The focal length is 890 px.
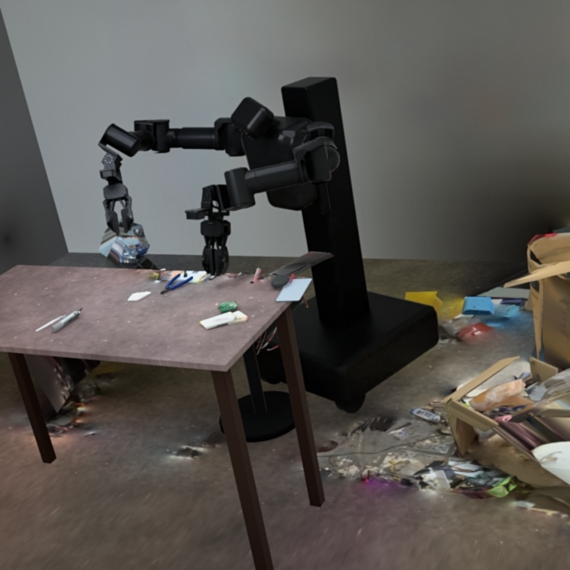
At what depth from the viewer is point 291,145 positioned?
3112 millimetres

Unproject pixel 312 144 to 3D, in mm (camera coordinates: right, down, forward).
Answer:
(84, -431, 2739)

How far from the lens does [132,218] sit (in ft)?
10.465

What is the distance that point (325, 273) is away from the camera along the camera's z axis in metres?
3.520

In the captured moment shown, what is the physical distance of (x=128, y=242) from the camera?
3561 mm

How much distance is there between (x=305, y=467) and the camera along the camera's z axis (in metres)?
2.904

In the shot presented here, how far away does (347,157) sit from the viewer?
11.162 ft

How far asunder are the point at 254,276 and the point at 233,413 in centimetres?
55.1

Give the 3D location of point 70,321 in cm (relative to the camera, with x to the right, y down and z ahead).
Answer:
(-66.2, 11.3, 275.3)

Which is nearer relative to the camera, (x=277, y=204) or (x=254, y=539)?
(x=254, y=539)

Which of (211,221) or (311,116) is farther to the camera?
(311,116)

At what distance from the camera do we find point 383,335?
3452 mm

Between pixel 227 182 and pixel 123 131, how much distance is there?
2.216ft

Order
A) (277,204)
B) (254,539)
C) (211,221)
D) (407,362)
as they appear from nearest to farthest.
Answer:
(254,539) → (211,221) → (277,204) → (407,362)

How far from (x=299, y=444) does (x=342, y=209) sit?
3.261 ft

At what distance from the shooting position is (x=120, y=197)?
3.189 metres

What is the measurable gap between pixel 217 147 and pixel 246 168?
2.317 feet
